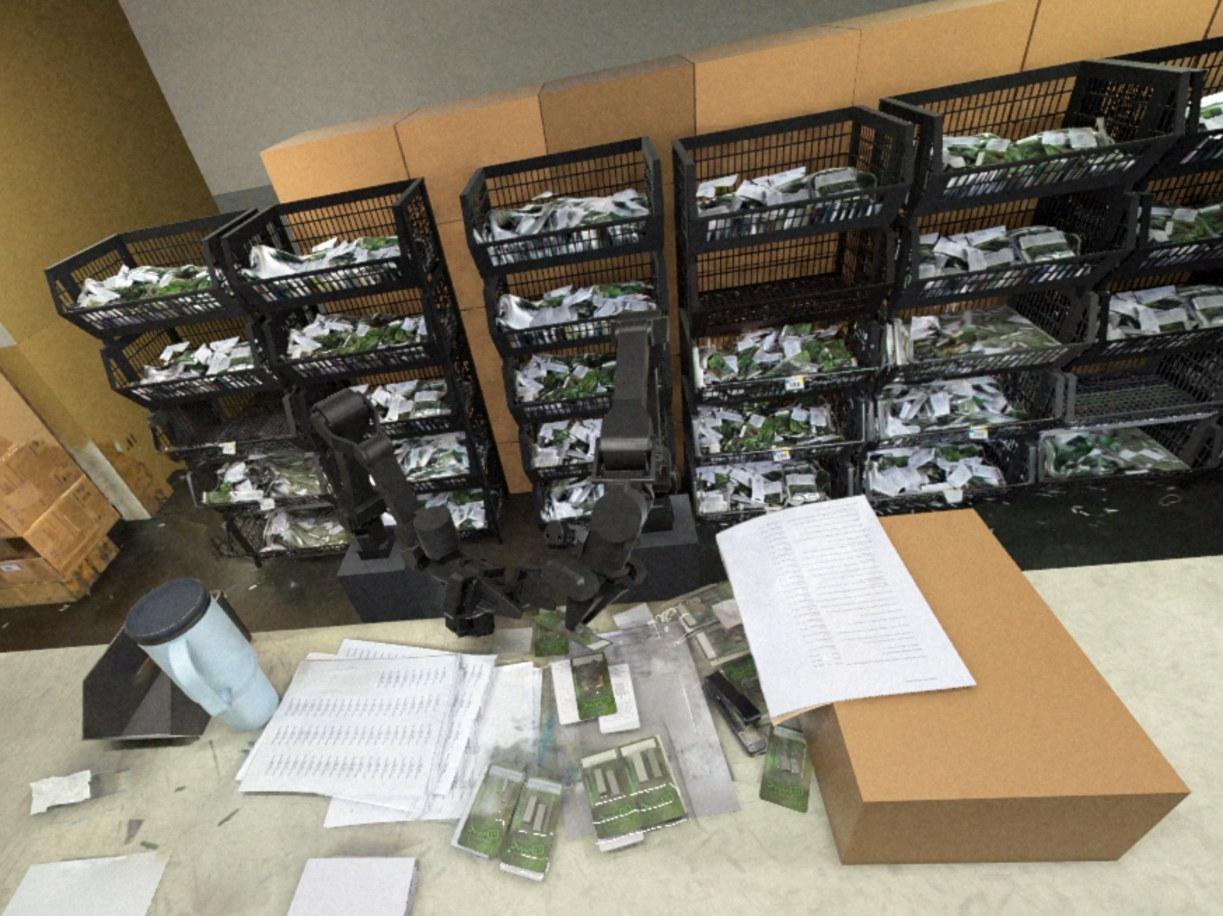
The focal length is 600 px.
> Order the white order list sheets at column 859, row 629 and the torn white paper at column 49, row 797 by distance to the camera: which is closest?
The nearer one is the white order list sheets.
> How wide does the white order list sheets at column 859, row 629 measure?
Approximately 212mm.
